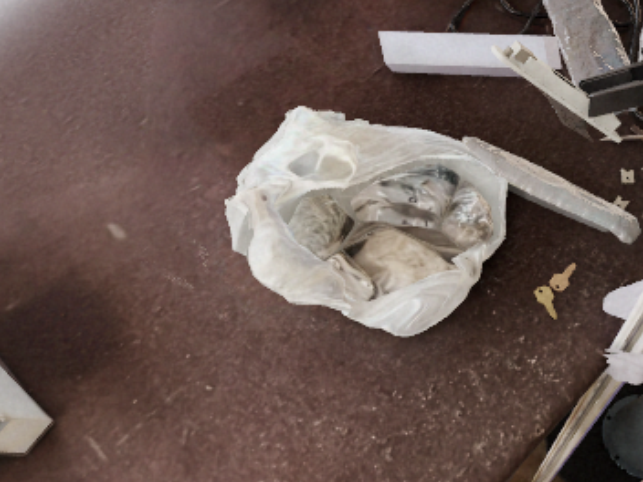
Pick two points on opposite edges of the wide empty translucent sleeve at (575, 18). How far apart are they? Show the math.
Real size ≈ 7.2 cm
Endpoints: (553, 27), (603, 9)
Apparent size = √((603 - 553)² + (27 - 9)²) = 53 px
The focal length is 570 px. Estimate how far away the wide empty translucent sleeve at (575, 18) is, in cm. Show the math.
Distance from the camera = focal length · real size / apparent size = 570 · 7.2 / 53 = 77.4 cm
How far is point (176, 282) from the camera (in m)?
0.722
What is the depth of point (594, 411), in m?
0.809
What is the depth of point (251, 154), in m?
0.788
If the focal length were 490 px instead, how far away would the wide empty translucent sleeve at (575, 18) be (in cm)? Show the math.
Distance from the camera = focal length · real size / apparent size = 490 · 7.2 / 53 = 66.6 cm
